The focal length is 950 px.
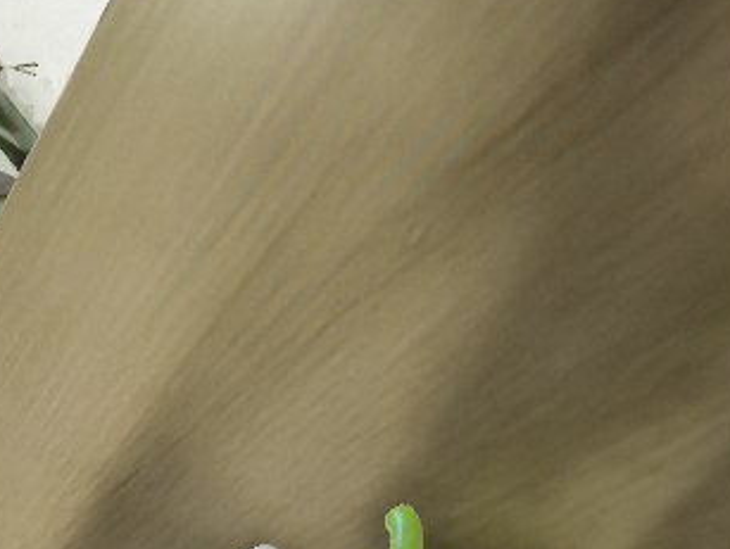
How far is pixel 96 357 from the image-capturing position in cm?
24.0

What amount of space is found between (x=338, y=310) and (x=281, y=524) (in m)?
0.056

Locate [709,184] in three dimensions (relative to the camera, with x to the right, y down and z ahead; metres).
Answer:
(0.048, -0.013, 0.131)

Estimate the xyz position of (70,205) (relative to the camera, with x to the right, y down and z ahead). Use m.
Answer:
(-0.068, -0.015, 0.232)

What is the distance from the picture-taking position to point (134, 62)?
8.08 inches

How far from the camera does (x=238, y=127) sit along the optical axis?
19.0 cm

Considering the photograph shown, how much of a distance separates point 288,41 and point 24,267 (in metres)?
0.110

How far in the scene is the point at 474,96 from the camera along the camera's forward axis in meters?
0.154

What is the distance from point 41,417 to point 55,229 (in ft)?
0.187

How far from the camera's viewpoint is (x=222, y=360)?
0.685ft

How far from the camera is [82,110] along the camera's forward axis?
0.723 ft

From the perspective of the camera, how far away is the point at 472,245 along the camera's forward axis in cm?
16.0

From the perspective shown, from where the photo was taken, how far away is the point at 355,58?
0.551ft

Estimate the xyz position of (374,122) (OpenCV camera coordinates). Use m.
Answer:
(0.002, -0.026, 0.168)

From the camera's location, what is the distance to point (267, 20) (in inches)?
7.05

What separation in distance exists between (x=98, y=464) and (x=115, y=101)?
0.095m

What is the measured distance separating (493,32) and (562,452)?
0.068 metres

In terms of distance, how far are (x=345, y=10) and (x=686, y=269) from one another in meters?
0.073
